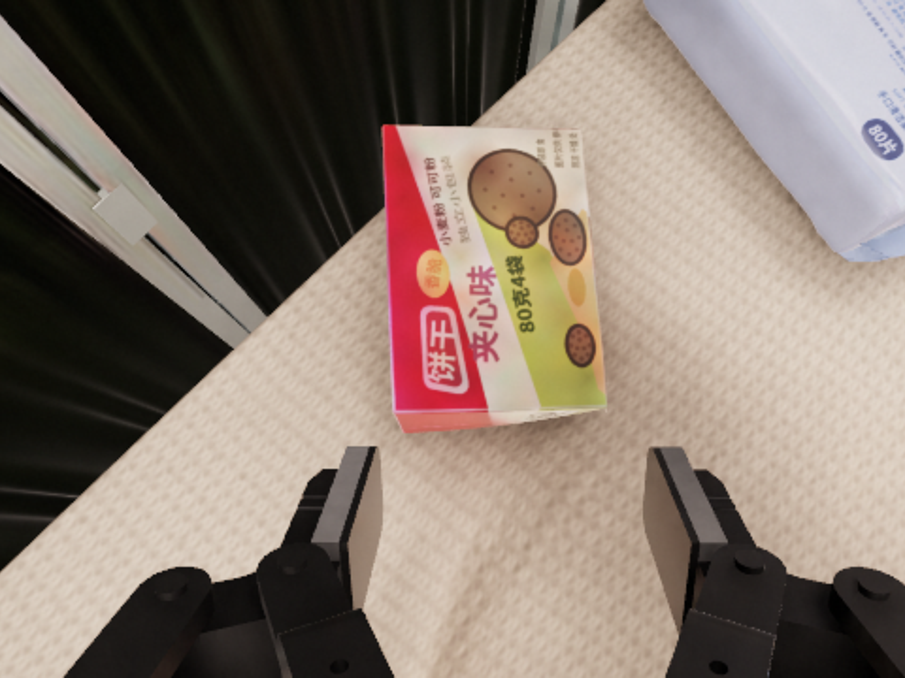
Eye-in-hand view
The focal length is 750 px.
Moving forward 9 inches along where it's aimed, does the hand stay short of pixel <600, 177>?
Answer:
yes
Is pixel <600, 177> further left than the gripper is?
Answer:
no
